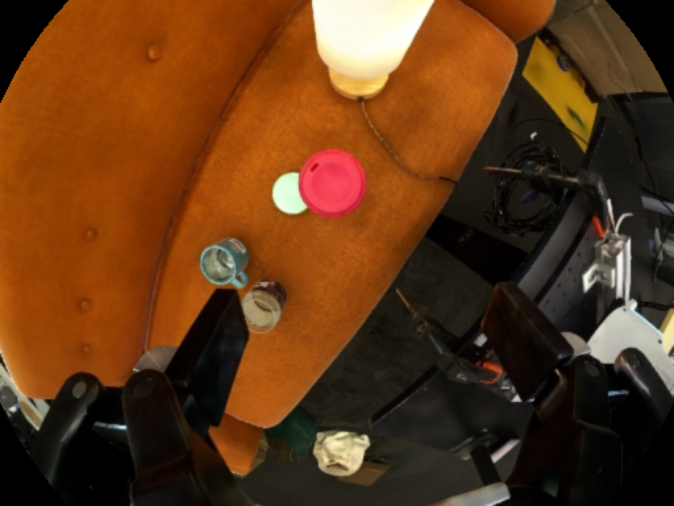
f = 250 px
Tell me if the glass jar located at (263, 301) is nearer to the camera than 9 inches. True or false?
False
How far is the blue mug located at (229, 264) from me, looking through this camera? No need to be exact. Use a full sentence.
Judging by eye, the blue mug located at (229, 264) is 21 inches from the camera.
i need the depth for the surface at (331, 314)
No need to be exact. Use a full sentence.
From where the picture was taken, the surface at (331, 314) is about 23 inches away.
Let me know the depth of the surface at (483, 125). No need to be exact. Tell me briefly.
The depth at the surface at (483, 125) is 19 inches.
